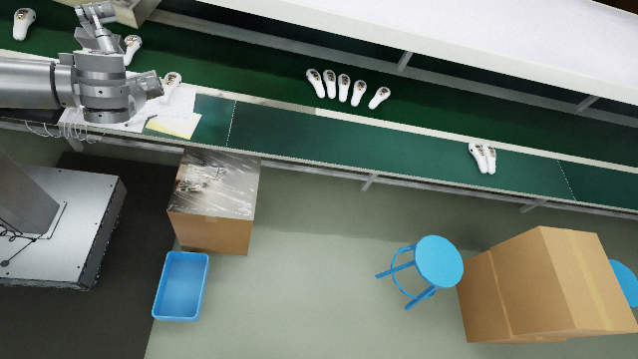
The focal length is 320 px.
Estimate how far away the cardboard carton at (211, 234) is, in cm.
160.8
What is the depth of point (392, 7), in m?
1.456
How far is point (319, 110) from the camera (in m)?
1.724
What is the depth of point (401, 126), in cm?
181.7
